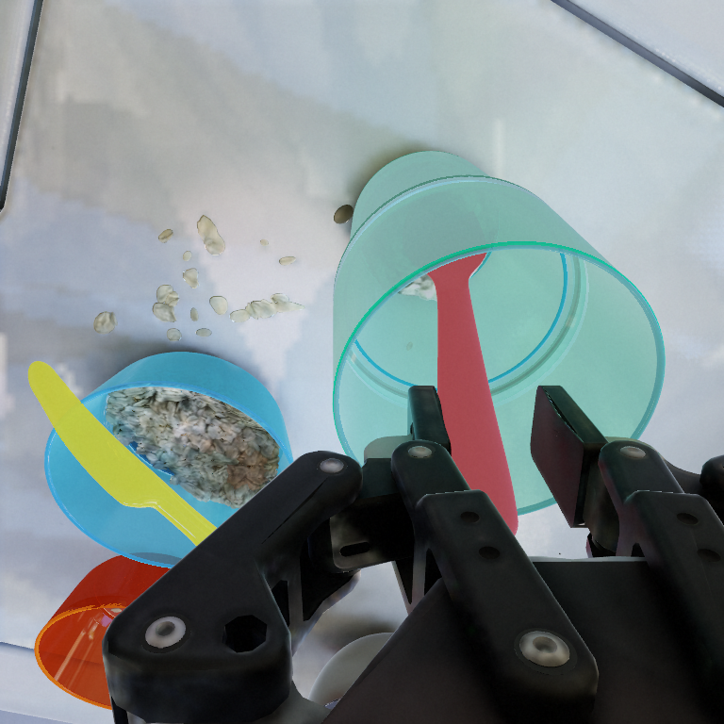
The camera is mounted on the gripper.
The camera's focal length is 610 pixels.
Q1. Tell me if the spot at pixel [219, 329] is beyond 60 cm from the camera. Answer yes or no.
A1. No

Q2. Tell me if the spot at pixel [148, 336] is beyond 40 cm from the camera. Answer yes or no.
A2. No

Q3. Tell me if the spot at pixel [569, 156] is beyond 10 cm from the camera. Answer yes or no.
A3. Yes

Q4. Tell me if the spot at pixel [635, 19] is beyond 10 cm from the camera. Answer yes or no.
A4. Yes

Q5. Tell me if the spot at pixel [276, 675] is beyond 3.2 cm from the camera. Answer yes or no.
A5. Yes

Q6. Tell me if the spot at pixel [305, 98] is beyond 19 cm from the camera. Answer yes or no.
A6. Yes

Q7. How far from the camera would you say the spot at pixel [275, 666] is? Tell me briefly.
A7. 7.6 cm.

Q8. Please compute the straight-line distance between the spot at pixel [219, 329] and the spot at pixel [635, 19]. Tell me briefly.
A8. Just about 22.2 cm.

